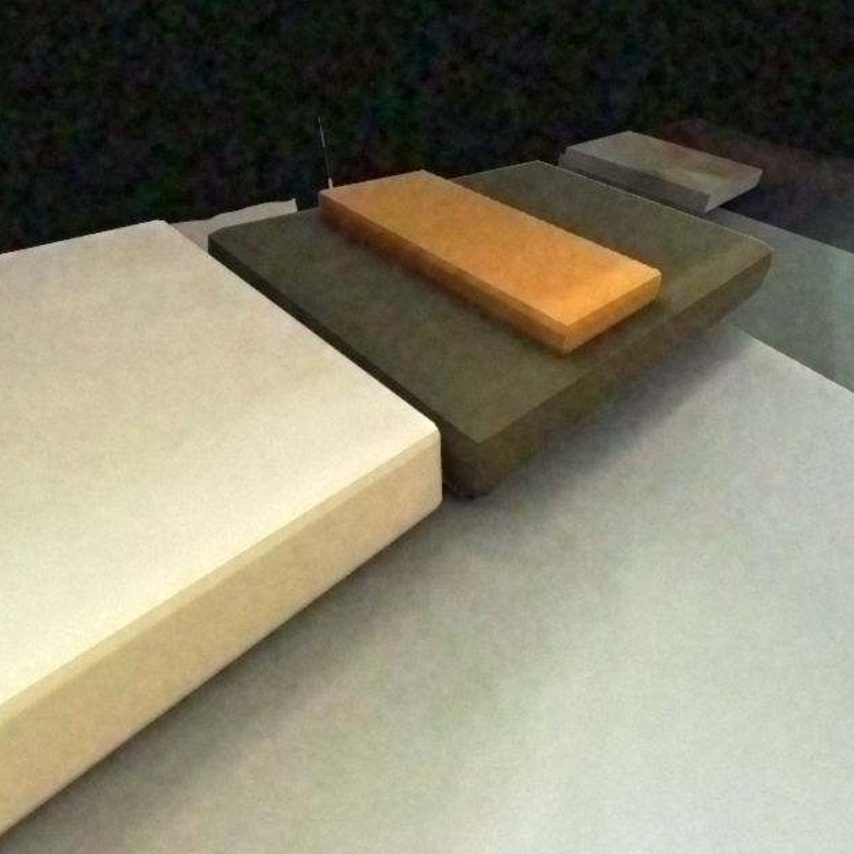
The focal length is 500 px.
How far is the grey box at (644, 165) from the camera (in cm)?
35.0
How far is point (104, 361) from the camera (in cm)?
12.3
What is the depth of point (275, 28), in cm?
75.2
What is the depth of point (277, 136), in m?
0.897
